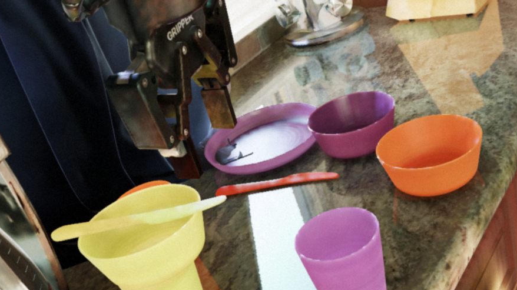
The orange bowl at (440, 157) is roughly 105 mm across.
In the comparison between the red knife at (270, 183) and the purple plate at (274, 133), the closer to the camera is the red knife.
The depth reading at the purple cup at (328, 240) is 586 mm.
